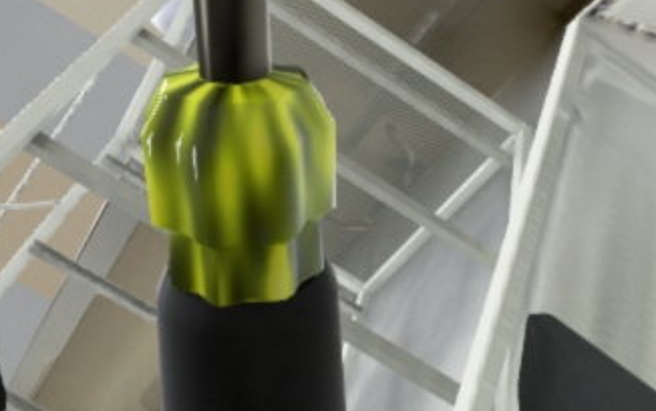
> Estimate the real-world distance between the spot at (266, 309) and the spot at (483, 359).
(A) 95 mm
(B) 145 mm
(C) 341 mm
(D) 223 mm
(D)
> Quick one: depth of the spot at (361, 25)?
(A) 442 mm
(B) 652 mm
(B)
> Estimate the distance between the camera and the spot at (21, 254).
(A) 669 mm
(B) 1042 mm
(C) 276 mm
(D) 430 mm
(A)
> What's the distance to the spot at (266, 309) from the camera position?
(A) 100 mm
(B) 32 mm
(C) 56 mm
(D) 176 mm
(A)
> Depth reading at the spot at (359, 178)?
(A) 534 mm
(B) 212 mm
(C) 337 mm
(A)
> How far apart are the spot at (361, 25) and the spot at (359, 178) in real space, point to point?
(A) 117 mm
(B) 75 mm
(C) 182 mm
(C)
